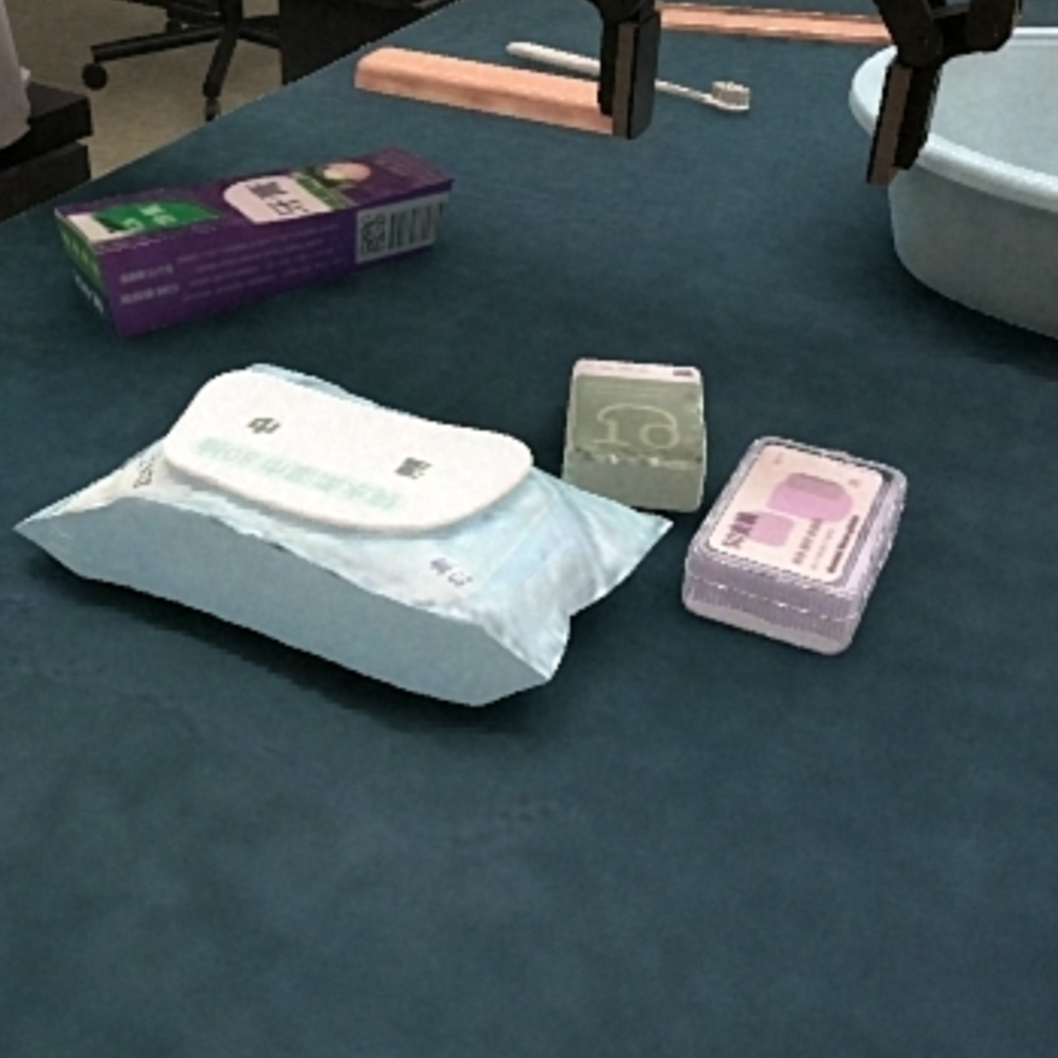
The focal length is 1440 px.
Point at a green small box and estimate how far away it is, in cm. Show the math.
Location: (632, 444)
Edges: (567, 428), (705, 441)
Size in pixels = √((705 - 567)² + (441 - 428)²) = 139 px
Actual size ≈ 5.1 cm
Distance = focal length · actual size / size in pixels = 1440 · 5.1 / 139 = 52.8 cm
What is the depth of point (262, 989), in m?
0.357
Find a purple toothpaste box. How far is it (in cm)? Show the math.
Location: (131, 289)
Edges: (72, 275), (445, 208)
Size in pixels = √((445 - 72)² + (275 - 208)²) = 379 px
Actual size ≈ 18.2 cm
Distance = focal length · actual size / size in pixels = 1440 · 18.2 / 379 = 69.2 cm
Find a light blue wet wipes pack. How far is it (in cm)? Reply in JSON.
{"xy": [286, 501], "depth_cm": 43.9}
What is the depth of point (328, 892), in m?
0.382
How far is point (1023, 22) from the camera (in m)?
1.099
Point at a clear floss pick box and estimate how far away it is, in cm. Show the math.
Location: (786, 559)
Edges: (709, 514), (881, 568)
Size in pixels = √((881 - 709)² + (568 - 514)²) = 180 px
Actual size ≈ 5.8 cm
Distance = focal length · actual size / size in pixels = 1440 · 5.8 / 180 = 46.4 cm
